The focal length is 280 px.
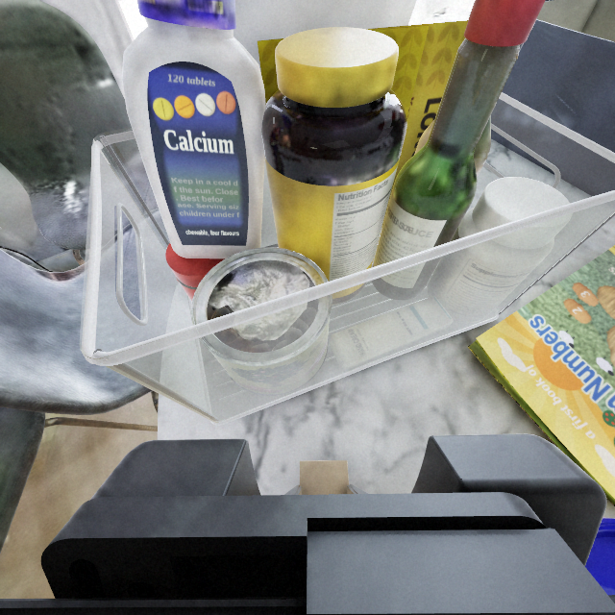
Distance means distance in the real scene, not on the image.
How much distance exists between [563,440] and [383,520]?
0.217 meters

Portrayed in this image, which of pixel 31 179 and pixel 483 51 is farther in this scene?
pixel 31 179

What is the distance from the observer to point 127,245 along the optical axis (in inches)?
27.65

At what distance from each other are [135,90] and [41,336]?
1.846 feet

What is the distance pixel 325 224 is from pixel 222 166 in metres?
0.064

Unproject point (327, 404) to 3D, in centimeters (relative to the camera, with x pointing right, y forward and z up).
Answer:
(1.4, 20.2, -7.0)

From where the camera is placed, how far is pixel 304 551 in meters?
0.032

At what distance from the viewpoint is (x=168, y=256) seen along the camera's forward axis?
0.666 feet

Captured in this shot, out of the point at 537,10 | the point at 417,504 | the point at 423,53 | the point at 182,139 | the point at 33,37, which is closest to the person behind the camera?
the point at 417,504

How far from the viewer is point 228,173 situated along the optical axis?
0.155m

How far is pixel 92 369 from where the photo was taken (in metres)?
0.513

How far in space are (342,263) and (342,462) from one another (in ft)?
0.394

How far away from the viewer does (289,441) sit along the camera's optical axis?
18.9 centimetres

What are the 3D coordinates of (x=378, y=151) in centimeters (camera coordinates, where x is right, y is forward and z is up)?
(3.3, 13.2, 7.4)

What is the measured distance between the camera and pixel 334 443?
0.188 metres

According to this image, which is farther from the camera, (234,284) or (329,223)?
(234,284)

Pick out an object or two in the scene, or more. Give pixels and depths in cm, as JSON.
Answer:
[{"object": "clear case", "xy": [485, 266], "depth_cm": 13.9}, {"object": "bottle", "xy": [201, 75], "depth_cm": 12.3}]

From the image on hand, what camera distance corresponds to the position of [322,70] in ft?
0.366
